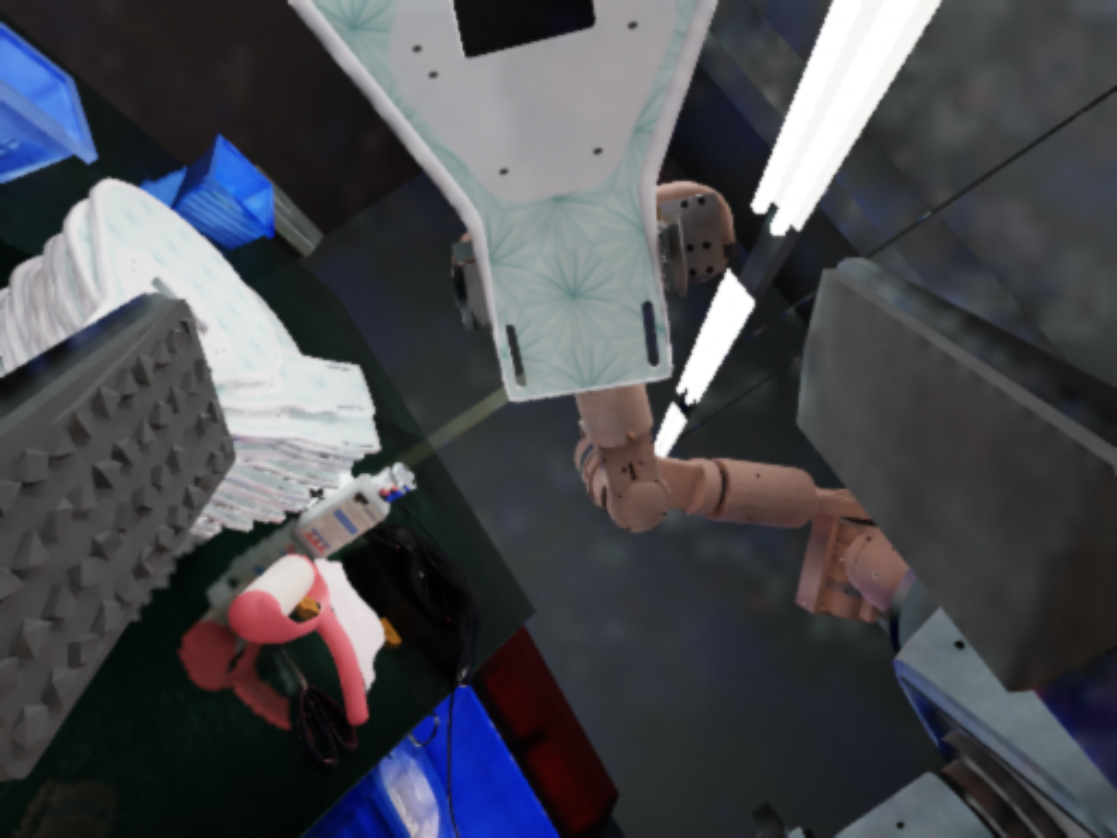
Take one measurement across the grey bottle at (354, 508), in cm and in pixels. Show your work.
Physical size ≈ 15.9 cm
Edges: (303, 543), (410, 471)
Size in the image = √((410 − 303)² + (543 − 471)²) = 129 px
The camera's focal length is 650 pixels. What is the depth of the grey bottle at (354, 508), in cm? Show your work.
Distance = focal length × physical size / size in the image = 650 × 15.9 / 129 = 80.1 cm
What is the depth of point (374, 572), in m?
0.895
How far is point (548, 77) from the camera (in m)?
0.235
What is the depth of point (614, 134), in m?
0.238
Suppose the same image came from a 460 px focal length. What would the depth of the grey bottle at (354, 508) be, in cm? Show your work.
Distance = focal length × physical size / size in the image = 460 × 15.9 / 129 = 56.7 cm
